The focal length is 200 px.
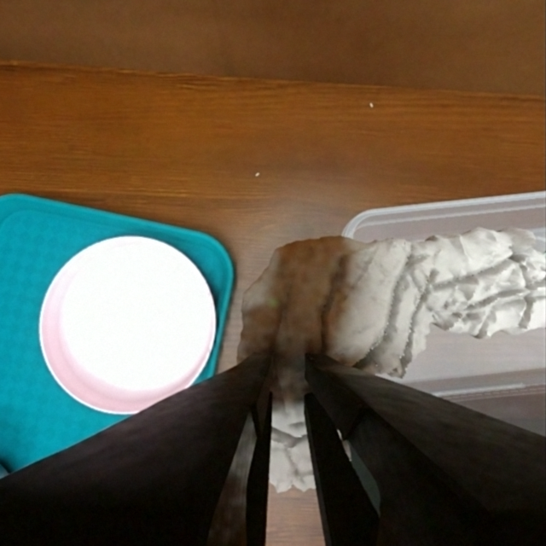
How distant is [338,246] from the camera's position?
0.073 meters

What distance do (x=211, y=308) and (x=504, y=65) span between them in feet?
1.399

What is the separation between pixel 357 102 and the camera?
0.257 metres

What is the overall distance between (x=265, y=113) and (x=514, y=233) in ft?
0.929

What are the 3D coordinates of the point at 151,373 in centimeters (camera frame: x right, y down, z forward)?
(-13.8, 11.4, 23.1)

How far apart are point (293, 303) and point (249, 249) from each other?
18.6 centimetres

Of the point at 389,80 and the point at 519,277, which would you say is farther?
the point at 389,80

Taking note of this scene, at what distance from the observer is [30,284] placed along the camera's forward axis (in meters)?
0.240

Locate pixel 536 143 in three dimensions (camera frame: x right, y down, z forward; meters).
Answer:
(0.329, -0.162, 0.254)

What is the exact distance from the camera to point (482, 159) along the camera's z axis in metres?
0.253

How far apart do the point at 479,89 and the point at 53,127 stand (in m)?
0.537

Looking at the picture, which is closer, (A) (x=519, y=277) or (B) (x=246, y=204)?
(A) (x=519, y=277)

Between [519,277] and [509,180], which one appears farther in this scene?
[509,180]

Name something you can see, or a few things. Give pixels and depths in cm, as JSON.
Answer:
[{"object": "pale pink round plate", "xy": [118, 347], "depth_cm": 23.3}]

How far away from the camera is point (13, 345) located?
236 millimetres

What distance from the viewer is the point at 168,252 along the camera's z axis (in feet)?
0.767

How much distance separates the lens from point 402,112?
0.841 feet

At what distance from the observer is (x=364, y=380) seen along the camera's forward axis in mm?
43
